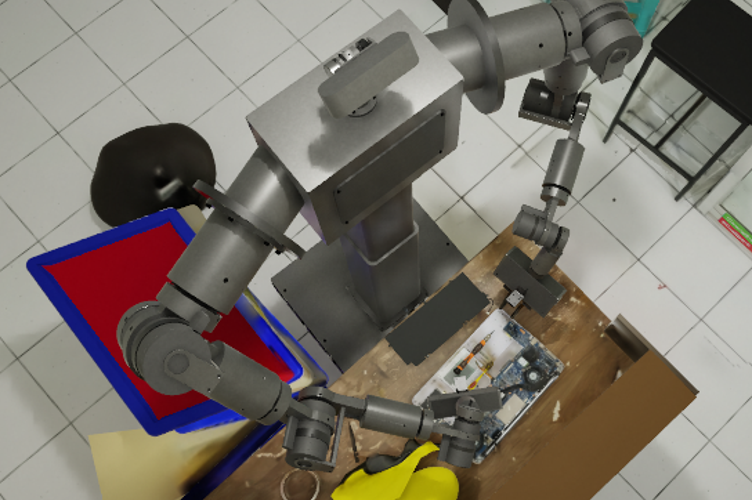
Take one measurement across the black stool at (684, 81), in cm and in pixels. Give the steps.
Real size ≈ 39.2 cm
Edges: (649, 50), (742, 132)
Apparent size = √((742 - 649)² + (132 - 50)²) = 124 px
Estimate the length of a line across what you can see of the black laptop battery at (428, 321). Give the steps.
Real size ≈ 27.5 cm
Edges: (394, 350), (474, 284)
Apparent size = √((474 - 394)² + (350 - 284)²) = 104 px
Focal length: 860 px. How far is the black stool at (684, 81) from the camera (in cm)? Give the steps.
Depth = focal length × real size / apparent size = 860 × 39.2 / 124 = 271.9 cm
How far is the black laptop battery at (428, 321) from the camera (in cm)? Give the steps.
Depth = focal length × real size / apparent size = 860 × 27.5 / 104 = 227.4 cm
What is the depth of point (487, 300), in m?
2.267
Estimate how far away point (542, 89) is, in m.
1.976
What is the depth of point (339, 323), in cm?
260.2
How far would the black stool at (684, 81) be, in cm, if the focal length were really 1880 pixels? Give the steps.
Depth = focal length × real size / apparent size = 1880 × 39.2 / 124 = 594.3 cm
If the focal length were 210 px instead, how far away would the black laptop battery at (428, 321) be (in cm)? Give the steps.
Depth = focal length × real size / apparent size = 210 × 27.5 / 104 = 55.5 cm
